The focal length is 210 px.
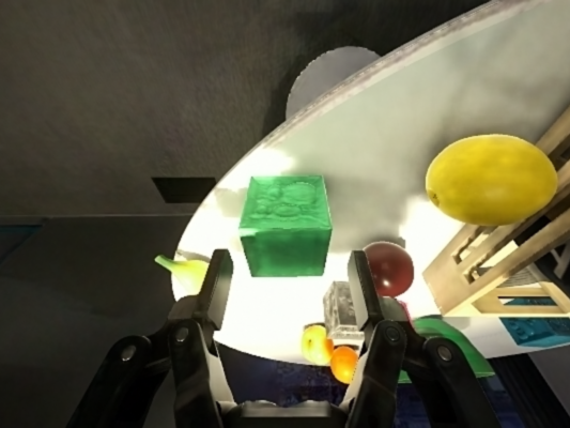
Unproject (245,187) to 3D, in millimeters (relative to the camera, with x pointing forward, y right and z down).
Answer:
(165, -30, -21)

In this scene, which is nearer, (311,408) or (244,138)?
(311,408)

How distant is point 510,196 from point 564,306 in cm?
24.2

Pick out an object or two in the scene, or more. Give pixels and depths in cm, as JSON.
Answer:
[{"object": "yellow fruit", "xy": [497, 167], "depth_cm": 9.5}, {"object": "green block", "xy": [283, 243], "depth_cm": 12.9}]

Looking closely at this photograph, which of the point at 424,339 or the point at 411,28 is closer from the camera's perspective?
the point at 424,339

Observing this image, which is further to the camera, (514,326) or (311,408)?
(514,326)

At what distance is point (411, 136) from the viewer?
0.426 ft

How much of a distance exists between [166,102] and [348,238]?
1.307 m

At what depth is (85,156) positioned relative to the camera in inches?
55.00

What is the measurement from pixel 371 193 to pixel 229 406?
6.05 inches

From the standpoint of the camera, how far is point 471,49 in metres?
0.098

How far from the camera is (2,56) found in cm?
103.5

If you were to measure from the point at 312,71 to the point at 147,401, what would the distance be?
119.0 centimetres

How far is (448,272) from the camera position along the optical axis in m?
0.204

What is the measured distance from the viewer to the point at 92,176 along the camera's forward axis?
1.503 meters

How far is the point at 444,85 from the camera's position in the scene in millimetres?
109

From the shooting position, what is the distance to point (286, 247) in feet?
0.434

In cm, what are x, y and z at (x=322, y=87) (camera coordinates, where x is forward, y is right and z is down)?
(102.7, 19.6, -63.5)
